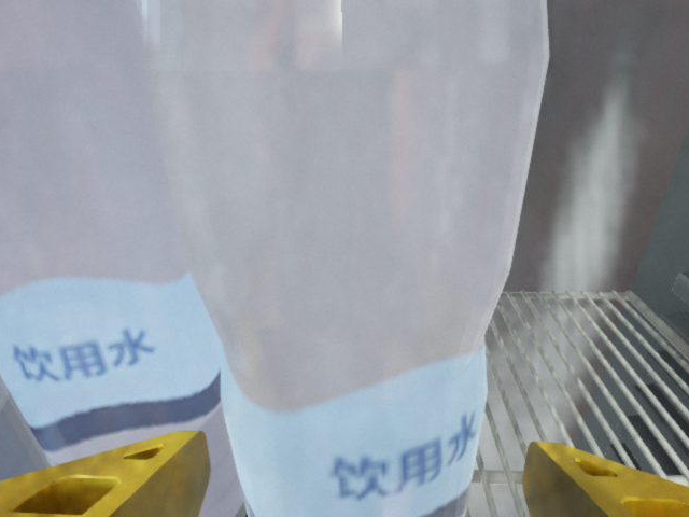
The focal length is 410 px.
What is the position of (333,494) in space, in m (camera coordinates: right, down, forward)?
(-0.002, 0.038, 0.066)

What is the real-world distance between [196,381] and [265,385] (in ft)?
0.19

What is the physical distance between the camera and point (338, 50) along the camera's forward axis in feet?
0.12

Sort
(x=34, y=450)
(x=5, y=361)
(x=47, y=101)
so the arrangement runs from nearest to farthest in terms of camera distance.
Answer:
1. (x=47, y=101)
2. (x=5, y=361)
3. (x=34, y=450)

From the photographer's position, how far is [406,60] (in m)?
0.04

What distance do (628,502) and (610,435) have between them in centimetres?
13.8

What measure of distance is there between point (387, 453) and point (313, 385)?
17 mm

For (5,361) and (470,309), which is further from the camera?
(5,361)

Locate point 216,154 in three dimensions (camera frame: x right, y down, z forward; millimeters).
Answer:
(-14, -11, 44)

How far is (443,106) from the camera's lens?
0.130 feet

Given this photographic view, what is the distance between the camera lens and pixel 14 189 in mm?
73

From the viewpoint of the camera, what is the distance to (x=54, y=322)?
87 mm

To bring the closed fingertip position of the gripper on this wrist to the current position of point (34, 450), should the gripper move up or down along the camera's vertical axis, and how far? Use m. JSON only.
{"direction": "down", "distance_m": 0.022}

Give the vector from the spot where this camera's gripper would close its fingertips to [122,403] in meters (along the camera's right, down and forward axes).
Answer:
(-0.057, -0.008, 0.010)

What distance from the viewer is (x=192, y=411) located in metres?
0.11

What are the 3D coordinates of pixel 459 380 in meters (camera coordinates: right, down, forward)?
(0.019, 0.020, 0.066)

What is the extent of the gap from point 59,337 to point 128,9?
0.07 metres

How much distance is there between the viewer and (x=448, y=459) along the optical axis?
0.07 m

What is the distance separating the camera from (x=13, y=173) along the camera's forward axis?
0.236ft

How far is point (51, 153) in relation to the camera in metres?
0.07

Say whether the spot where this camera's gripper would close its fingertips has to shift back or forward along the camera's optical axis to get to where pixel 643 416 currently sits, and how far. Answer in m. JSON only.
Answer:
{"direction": "forward", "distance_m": 0.095}

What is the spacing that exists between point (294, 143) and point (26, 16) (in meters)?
0.06

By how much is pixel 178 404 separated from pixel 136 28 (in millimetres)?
88

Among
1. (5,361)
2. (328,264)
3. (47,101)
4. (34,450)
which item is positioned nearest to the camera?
(328,264)

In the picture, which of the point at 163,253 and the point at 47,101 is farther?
the point at 163,253

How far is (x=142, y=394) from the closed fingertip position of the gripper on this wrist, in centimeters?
5.5

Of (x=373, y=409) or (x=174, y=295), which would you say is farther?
(x=174, y=295)
